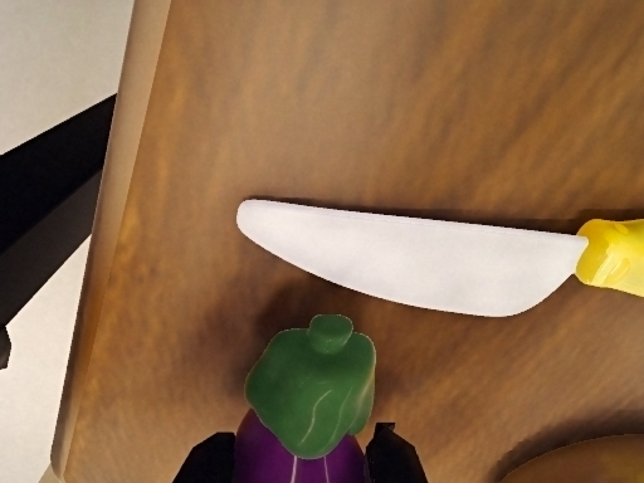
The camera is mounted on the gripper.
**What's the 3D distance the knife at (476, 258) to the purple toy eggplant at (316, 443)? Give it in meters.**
around 0.051 meters

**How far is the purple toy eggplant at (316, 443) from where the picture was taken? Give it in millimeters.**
around 79 millimeters

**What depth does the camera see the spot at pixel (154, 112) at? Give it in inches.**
around 3.1 inches

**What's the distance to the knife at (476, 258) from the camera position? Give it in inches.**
around 3.5 inches

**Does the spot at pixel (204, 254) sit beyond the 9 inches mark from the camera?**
nope

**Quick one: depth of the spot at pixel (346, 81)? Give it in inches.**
around 3.0 inches

